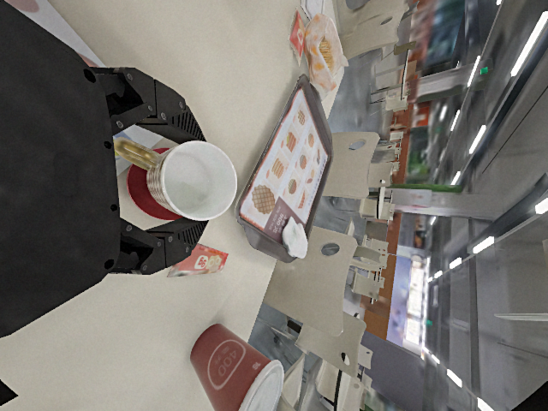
Is it more than 0.18 meters from the camera to the printed tray liner near (298,146)?
Answer:
Yep
Is it more than 0.2 meters from the camera to the dark gray serving tray near (282,255)?
Answer:
Yep
Is it more than 0.1 meters from the camera to the white brown patterned mug near (205,175)?
Answer:
Yep
Is it more than 0.5 meters from the camera to the chair near (352,43)?
Answer:
Yep
Is it more than 0.57 meters from the camera to the white crumpled napkin near (296,243)?
Answer:
Nope
Is it more than 0.1 meters from the camera to the red paper cup near (222,384)?
Answer:
Yep
